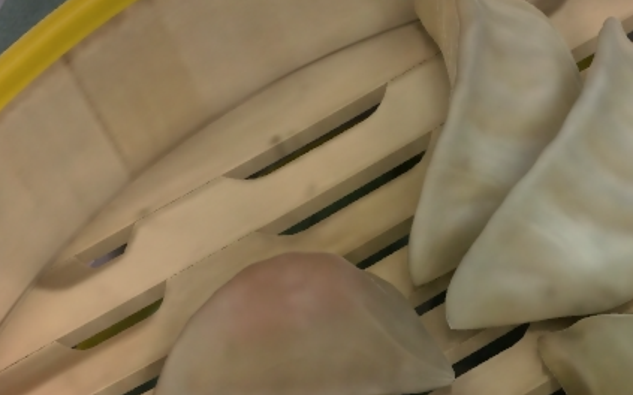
Q1. I want to know how far the surface at (x=77, y=32) is from the camera. In inches, please. Return JSON.
A1. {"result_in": 11.4}

Q2. Tell me how far into the scene the surface at (x=220, y=187) sits, measured from the camera. In inches, please. Return JSON.
A2. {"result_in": 12.2}

Q3. What distance separates the surface at (x=192, y=15) from the camera? In inches, please. Return JSON.
A3. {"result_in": 12.0}

Q4. How far does the camera sit from the surface at (x=228, y=51)? In inches, please. Return JSON.
A4. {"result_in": 12.3}

Q5. distance from camera to the surface at (x=6, y=11)? In inches, please. Return JSON.
A5. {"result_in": 15.6}

